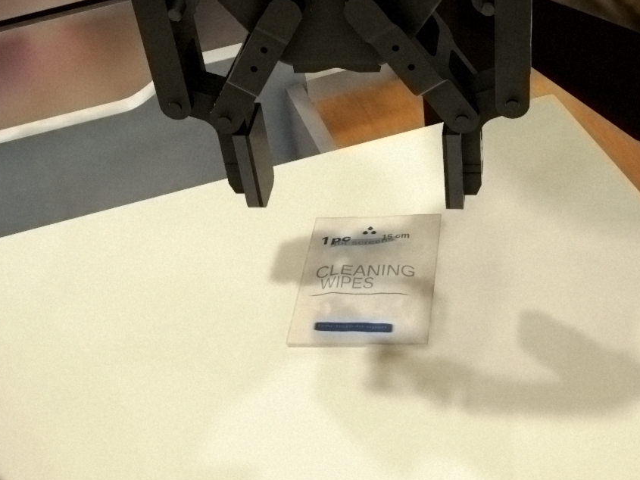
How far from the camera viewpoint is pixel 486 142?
0.55m

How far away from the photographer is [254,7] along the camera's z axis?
38.8 cm

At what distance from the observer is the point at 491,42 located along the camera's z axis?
0.86 m

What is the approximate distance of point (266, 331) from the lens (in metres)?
0.46

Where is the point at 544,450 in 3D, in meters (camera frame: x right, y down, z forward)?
(0.080, 0.075, 0.398)

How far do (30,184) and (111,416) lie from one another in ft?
1.13

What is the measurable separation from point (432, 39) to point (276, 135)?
38.4 cm

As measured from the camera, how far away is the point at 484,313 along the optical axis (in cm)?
45.5

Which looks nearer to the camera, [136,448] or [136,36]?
[136,448]

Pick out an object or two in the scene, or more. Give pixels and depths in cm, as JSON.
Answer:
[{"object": "small cleaning wipe sachet", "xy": [355, 257], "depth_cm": 48.6}]

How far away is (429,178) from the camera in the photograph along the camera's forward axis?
52.8 centimetres

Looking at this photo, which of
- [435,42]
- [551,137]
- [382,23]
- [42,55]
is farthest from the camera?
[42,55]

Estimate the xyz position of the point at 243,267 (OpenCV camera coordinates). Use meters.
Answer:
(-0.033, 0.012, 0.494)

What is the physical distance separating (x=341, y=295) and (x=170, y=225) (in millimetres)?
100

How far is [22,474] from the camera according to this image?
1.374 ft

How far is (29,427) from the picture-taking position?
436 mm

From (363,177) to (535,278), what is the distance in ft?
0.35

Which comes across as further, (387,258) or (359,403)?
(387,258)
